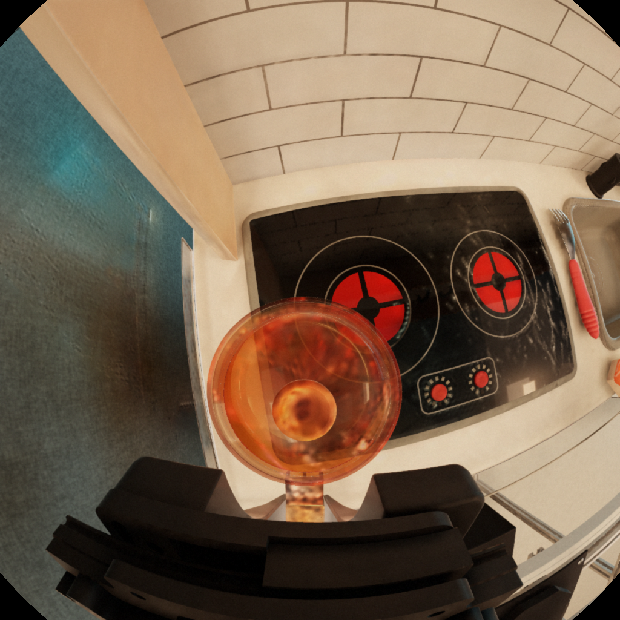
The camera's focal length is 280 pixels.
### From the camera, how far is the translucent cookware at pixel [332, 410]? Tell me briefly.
About 3.8 in from the camera.

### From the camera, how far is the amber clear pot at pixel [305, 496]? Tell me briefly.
About 4.5 in from the camera.

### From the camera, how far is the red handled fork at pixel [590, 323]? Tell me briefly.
About 6.6 in from the camera.

